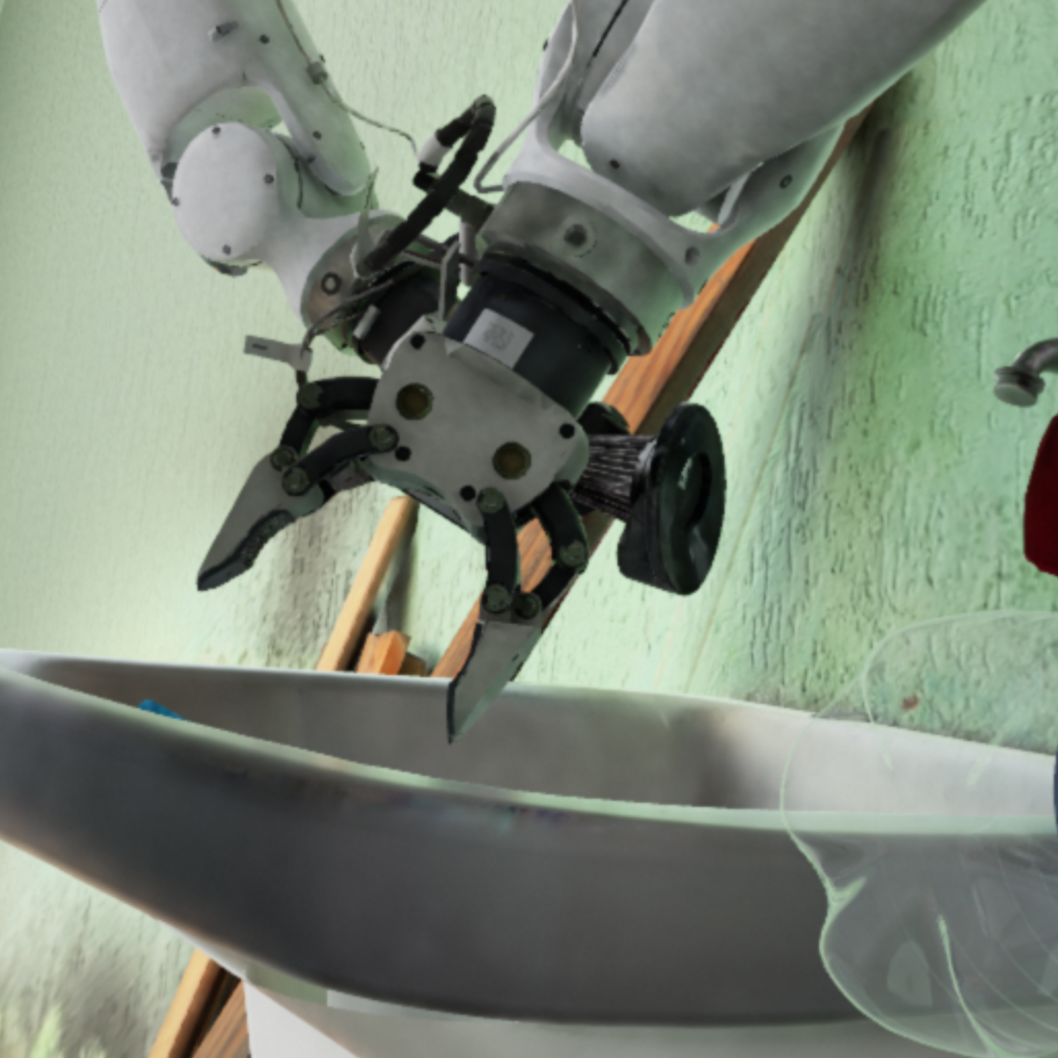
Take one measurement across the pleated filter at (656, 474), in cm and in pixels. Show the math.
Real size ~ 9.1 cm
Endpoints: (625, 577), (679, 403)
Size in the image = sqrt((679 - 625)**2 + (577 - 403)**2) = 182 px
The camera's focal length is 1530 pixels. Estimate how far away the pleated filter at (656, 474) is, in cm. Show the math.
Depth = focal length * real size / size in the image = 1530 * 9.1 / 182 = 76.5 cm
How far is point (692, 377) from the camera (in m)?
0.880
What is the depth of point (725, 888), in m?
0.336
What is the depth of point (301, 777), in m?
0.331
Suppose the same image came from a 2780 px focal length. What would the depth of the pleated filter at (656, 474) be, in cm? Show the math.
Depth = focal length * real size / size in the image = 2780 * 9.1 / 182 = 139.0 cm
